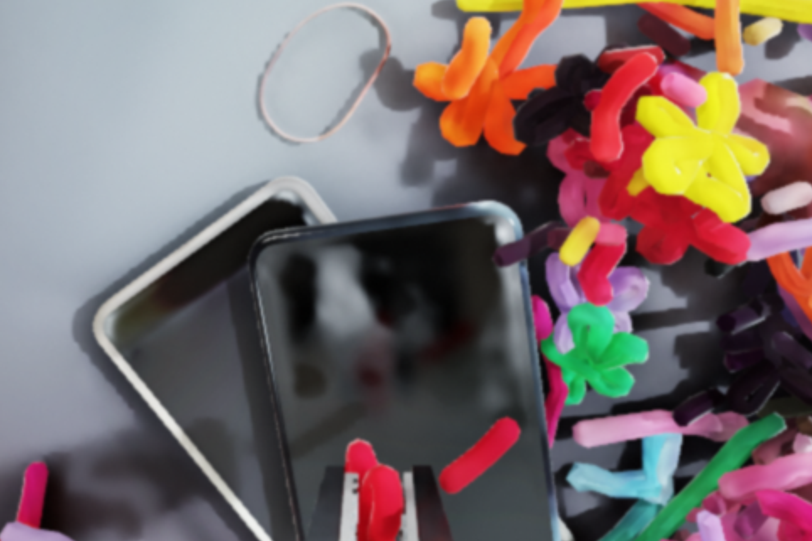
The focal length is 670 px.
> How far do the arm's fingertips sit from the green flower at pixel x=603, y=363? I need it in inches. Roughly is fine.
My estimate: 3 in.
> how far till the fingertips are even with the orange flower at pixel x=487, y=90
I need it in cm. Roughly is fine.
The orange flower at pixel x=487, y=90 is 5 cm ahead.
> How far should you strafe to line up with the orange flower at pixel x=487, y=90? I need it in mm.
Best guess: 32 mm to the right.
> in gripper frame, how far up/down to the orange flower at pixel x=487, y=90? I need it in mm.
Move the gripper 101 mm up.
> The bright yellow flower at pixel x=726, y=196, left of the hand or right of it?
right
